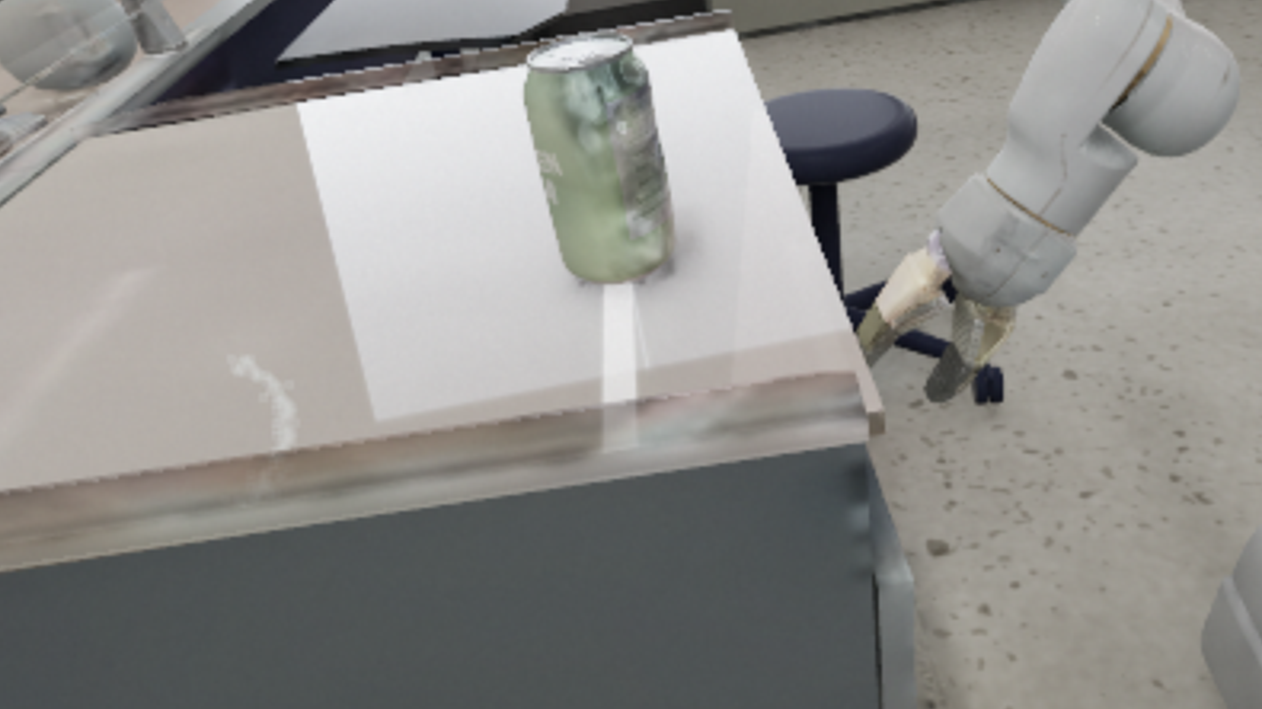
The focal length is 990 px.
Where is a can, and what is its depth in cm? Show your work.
Pixel: (618, 183)
Opposite edges: (576, 35), (622, 283)
Size in the image = √((622 − 576)² + (283 − 35)²) = 252 px
Actual size ≈ 13.2 cm
Depth = focal length × actual size / size in the image = 990 × 13.2 / 252 = 51.9 cm
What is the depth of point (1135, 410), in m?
1.708
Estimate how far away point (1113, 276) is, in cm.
207.0
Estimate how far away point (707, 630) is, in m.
0.493
